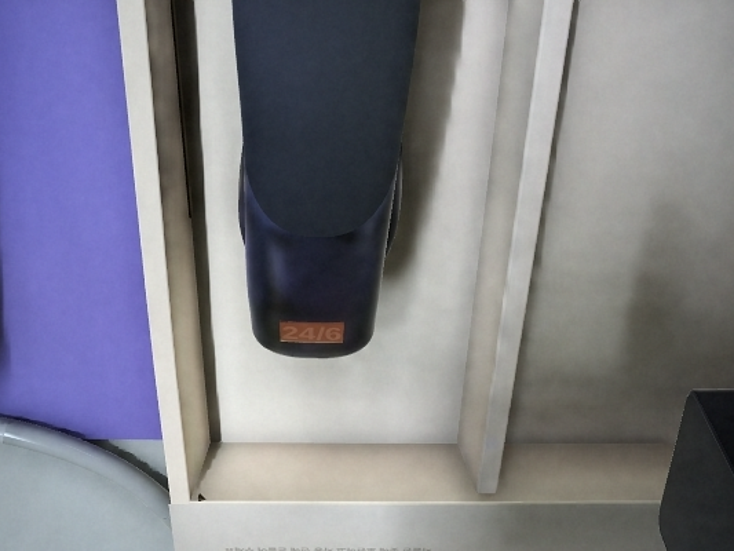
The picture puts the spot at pixel column 675, row 317 at a depth of two hundred seventy-three millimetres.
A string stretched from the black stapler seen at column 305, row 244 to the coiled light grey cable seen at column 26, row 440 would measure one hundred forty-six millimetres.
From the viewpoint of this photo, the black stapler seen at column 305, row 244 is one hundred ninety millimetres away.
The camera is separated from the coiled light grey cable seen at column 26, row 440 by two hundred eighty-six millimetres.
The camera is separated from the spot at pixel column 709, row 272 by two hundred sixty-five millimetres.
The spot at pixel column 665, row 24 sits two hundred twenty-five millimetres from the camera.
The estimated depth of the spot at pixel column 623, row 444 from the camera is two hundred ninety-nine millimetres.
